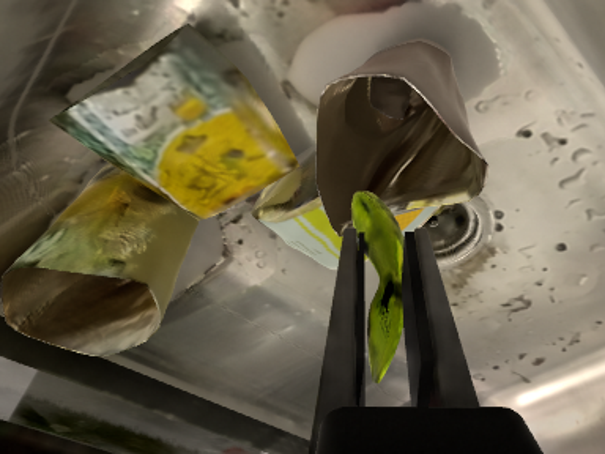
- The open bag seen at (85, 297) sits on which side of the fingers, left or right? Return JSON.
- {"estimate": "left"}
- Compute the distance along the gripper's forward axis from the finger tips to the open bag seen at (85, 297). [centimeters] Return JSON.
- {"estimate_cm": 8.9}
